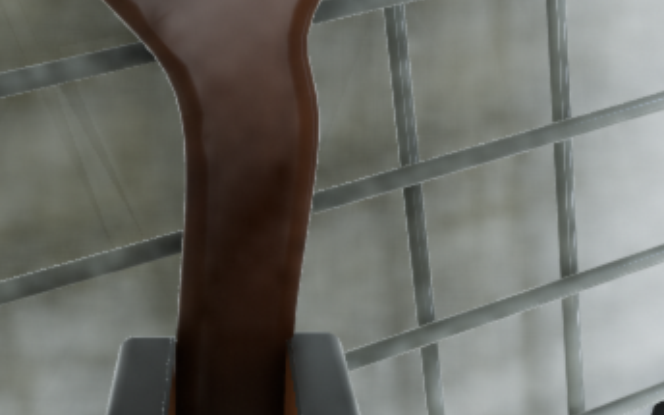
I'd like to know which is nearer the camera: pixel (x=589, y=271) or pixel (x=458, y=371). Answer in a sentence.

In this photo, of pixel (x=589, y=271) and pixel (x=458, y=371), the one closer to the camera is pixel (x=589, y=271).

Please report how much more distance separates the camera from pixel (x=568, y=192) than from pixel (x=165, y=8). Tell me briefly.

The extra depth of pixel (x=568, y=192) over pixel (x=165, y=8) is 2.2 inches.

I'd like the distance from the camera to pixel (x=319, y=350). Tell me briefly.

The photo places pixel (x=319, y=350) at a depth of 4.5 inches.

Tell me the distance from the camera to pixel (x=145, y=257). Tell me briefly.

Along the camera's viewing axis, pixel (x=145, y=257) is 5.0 inches out.

